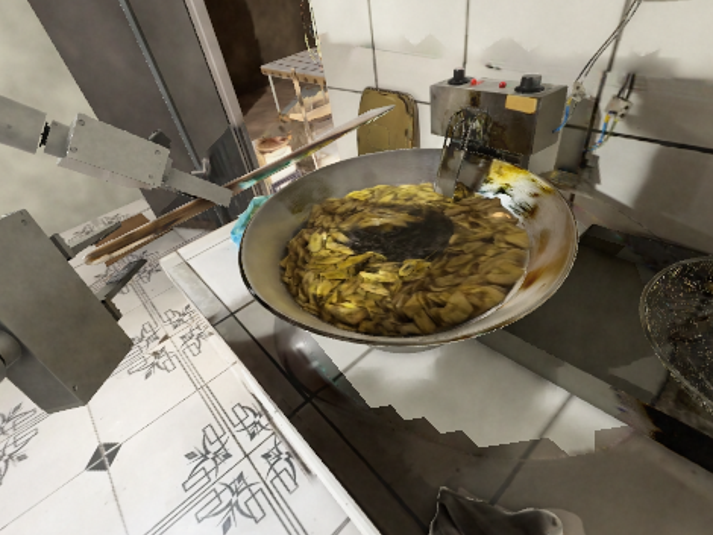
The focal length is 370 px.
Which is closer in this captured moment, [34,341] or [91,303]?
[34,341]

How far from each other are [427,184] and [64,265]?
0.71 metres

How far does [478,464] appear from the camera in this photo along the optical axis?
0.54m

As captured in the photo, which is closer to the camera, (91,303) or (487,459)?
(91,303)

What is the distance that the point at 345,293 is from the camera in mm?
617

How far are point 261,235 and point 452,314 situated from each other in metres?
0.40

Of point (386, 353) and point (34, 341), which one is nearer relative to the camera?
point (34, 341)

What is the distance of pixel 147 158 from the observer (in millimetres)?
394

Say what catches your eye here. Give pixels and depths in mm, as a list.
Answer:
- steel fryer control box (508, 120): 710 mm
- large pan (276, 215): 792 mm
- long wooden spatula (287, 162): 581 mm

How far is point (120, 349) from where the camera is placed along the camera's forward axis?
1.252ft

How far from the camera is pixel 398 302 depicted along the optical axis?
22.98 inches

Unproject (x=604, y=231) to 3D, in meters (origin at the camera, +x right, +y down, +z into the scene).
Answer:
(0.546, -0.080, 0.810)

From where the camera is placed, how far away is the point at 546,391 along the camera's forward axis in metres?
0.61

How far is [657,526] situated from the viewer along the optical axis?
457mm

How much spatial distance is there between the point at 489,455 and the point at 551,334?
271 mm

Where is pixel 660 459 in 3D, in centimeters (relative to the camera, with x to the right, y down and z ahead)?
(42.8, 27.1, 51.2)

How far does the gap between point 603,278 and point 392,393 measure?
51.7cm

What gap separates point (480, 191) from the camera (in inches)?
31.96
